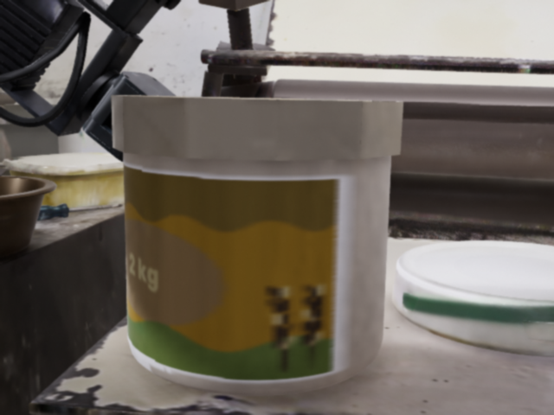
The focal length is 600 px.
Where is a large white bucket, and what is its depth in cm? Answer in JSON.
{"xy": [231, 286], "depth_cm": 27.5}
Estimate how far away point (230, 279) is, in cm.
27.4
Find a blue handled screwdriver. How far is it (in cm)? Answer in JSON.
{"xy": [54, 213], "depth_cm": 79.9}
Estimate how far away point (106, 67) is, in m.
0.468
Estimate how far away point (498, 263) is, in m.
0.436
